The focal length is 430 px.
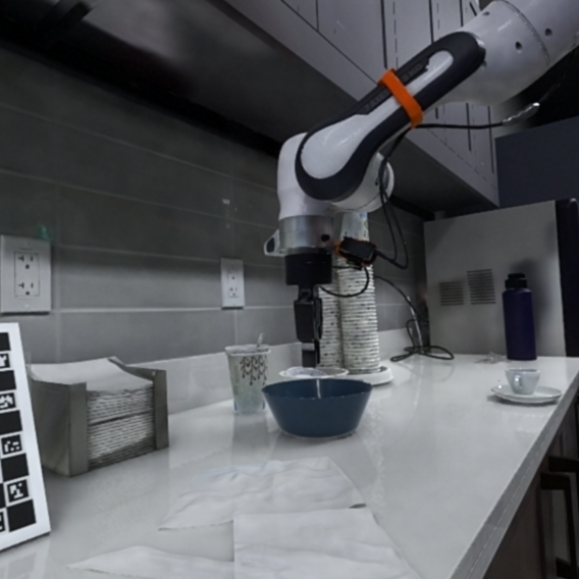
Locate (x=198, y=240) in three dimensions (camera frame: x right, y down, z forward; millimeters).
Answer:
(-200, -108, 934)

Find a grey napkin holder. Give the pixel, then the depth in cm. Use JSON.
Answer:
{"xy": [62, 412], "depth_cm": 52.2}

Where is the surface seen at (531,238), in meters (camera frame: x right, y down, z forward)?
(0.867, -0.184, 1.549)

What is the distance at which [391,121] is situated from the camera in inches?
20.03

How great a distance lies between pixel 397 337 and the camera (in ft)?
5.495

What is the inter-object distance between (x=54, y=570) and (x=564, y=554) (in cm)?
106.2

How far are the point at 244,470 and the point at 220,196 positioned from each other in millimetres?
662

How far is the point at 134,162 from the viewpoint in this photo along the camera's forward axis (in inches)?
32.27

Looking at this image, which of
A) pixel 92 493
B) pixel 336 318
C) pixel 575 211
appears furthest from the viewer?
pixel 575 211

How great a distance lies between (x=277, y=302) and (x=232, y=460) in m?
0.617

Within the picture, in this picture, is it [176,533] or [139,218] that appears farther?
[139,218]

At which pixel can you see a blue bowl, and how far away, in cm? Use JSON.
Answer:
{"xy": [296, 413], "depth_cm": 61.3}

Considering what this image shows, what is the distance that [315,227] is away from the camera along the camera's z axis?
25.22 inches

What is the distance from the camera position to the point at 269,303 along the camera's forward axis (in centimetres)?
111.2

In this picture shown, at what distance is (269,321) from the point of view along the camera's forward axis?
43.59 inches

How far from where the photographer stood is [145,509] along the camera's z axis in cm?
41.9

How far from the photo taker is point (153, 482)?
486 mm

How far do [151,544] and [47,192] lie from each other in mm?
571

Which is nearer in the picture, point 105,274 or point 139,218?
point 105,274

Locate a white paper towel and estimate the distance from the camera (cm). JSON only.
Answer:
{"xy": [341, 556], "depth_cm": 32.1}

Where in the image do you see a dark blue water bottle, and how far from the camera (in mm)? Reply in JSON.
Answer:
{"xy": [517, 321], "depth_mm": 1415}
